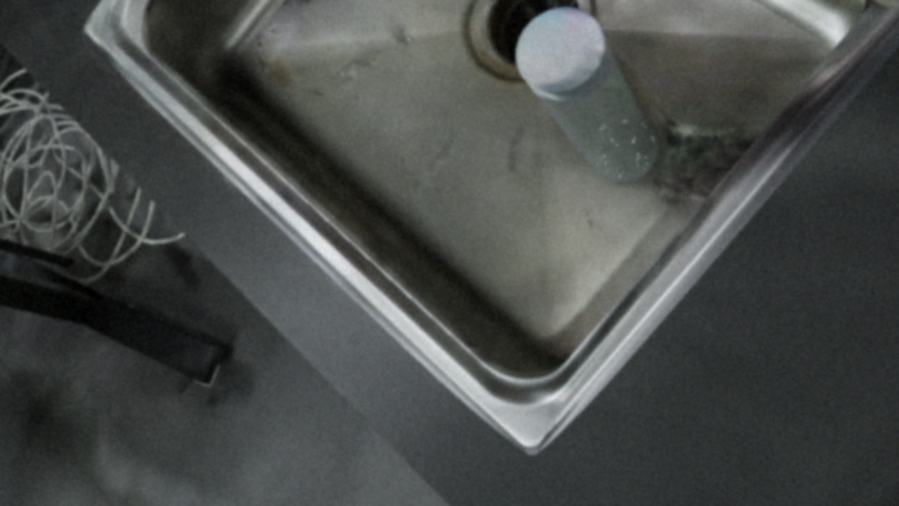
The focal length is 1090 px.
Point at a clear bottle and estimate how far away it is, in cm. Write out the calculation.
Position in the image: (611, 122)
Edges: (574, 145), (641, 106)
Span in pixels = sqrt((641 - 574)^2 + (145 - 106)^2) = 78 px
True span ≈ 5.5 cm
Distance = focal length * true span / span in pixels = 1090 * 5.5 / 78 = 76.9 cm
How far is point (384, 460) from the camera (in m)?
1.676
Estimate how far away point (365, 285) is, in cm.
79.4
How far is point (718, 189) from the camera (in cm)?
70.9
